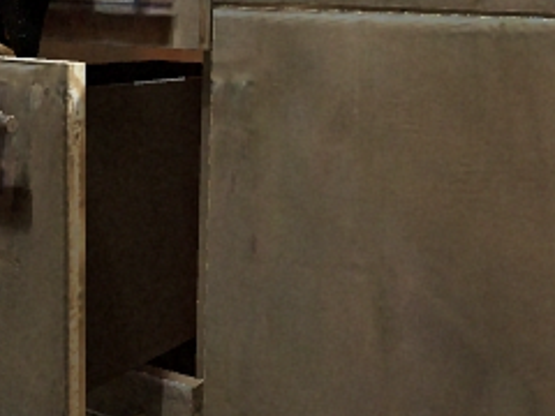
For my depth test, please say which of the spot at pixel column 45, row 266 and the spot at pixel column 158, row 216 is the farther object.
The spot at pixel column 158, row 216 lies farther out.

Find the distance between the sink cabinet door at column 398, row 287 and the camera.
Approximately 27.6 inches.

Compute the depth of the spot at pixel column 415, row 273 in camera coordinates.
I'd say 27.2 inches.

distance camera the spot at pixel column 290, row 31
Maybe 27.9 inches.

